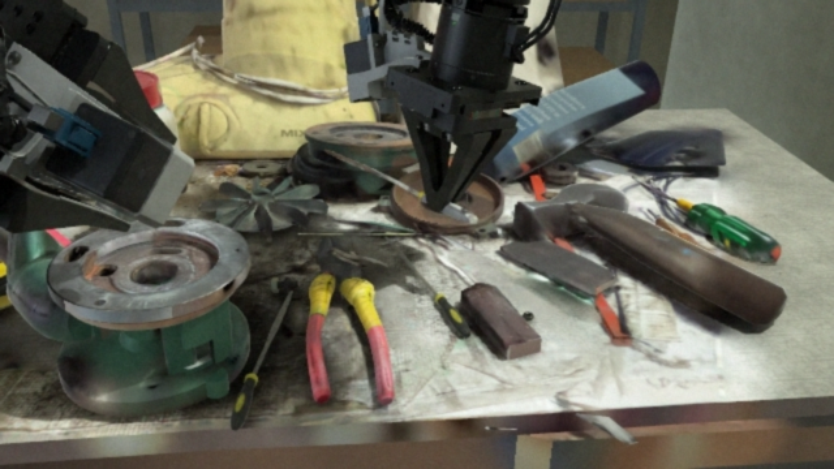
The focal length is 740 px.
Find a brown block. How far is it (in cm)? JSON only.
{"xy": [490, 302], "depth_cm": 54.0}
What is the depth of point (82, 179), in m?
0.266
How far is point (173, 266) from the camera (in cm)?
47.5
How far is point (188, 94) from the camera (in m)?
0.771
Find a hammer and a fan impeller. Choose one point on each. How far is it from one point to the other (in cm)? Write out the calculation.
Hammer: pixel (560, 218), depth ~ 64.3 cm
Fan impeller: pixel (274, 216), depth ~ 66.8 cm
Difference in the image plane ~ 25.3 cm
Depth difference = 66.8 - 64.3 = 2.5 cm
Total distance = sqrt(difference in the image plane**2 + depth difference**2) = sqrt(25.3**2 + 2.5**2) = 25.4 cm
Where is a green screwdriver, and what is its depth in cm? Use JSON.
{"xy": [753, 245], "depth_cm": 62.0}
